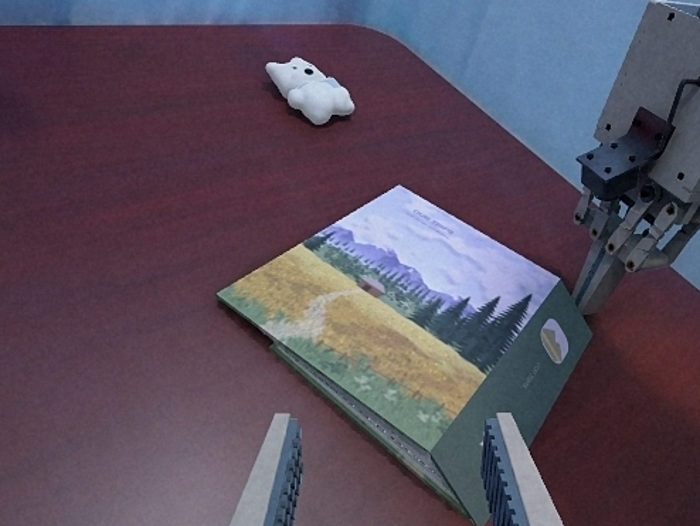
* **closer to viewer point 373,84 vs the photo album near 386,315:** The photo album near 386,315
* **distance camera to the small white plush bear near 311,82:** 47.1 centimetres
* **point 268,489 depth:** 12.6 centimetres
